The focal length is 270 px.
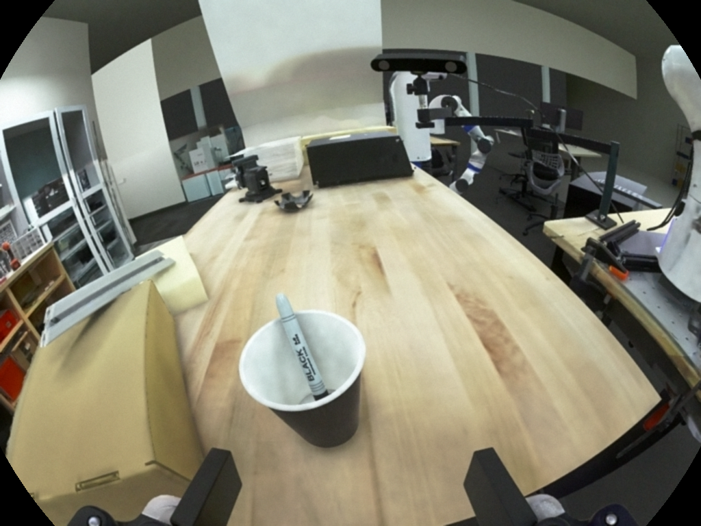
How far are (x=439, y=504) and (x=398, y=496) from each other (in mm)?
35

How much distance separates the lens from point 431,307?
0.349 m

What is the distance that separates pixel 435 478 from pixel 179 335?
0.387m

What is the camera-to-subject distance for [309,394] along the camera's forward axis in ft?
0.816

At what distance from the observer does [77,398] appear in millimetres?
148

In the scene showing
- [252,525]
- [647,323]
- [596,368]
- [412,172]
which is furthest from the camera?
[412,172]

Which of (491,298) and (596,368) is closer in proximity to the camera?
(596,368)

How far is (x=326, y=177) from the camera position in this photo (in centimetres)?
86.6

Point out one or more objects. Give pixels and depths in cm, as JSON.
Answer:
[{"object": "black box", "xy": [342, 166], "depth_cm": 85.2}, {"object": "marker pen", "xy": [307, 371], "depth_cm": 19.8}, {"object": "small curved bracket", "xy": [289, 199], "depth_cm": 78.8}, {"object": "silver metal rail", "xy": [70, 317], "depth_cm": 20.8}, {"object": "black stand", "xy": [253, 172], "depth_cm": 82.0}]

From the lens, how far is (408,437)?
20.6 centimetres

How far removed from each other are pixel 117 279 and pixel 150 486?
12.70 inches

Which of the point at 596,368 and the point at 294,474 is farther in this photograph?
the point at 596,368

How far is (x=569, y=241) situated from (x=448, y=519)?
0.545m

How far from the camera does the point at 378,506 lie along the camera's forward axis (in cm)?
15.5

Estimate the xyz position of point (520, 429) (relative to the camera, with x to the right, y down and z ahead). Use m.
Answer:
(0.158, 0.154, 0.186)

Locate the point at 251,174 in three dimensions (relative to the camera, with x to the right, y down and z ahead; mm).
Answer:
(-333, -299, 845)

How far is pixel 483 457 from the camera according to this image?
6.8 cm

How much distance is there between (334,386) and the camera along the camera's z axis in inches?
9.79
